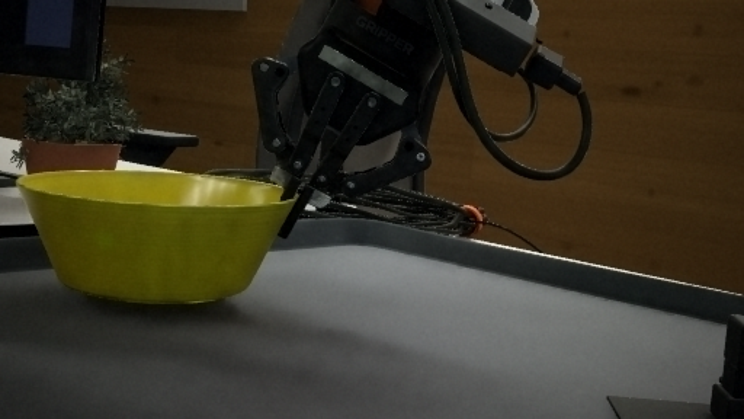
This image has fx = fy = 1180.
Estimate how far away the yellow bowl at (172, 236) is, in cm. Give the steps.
True size ~ 14.1 cm
Edge pixels: (37, 231), (271, 243)
Size in the image = sqrt((271 - 37)**2 + (243 - 231)**2) = 234 px
Depth = focal length * true size / size in the image = 1180 * 14.1 / 234 = 71.1 cm
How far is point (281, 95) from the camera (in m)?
1.957
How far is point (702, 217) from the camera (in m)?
2.512
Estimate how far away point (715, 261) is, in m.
2.494
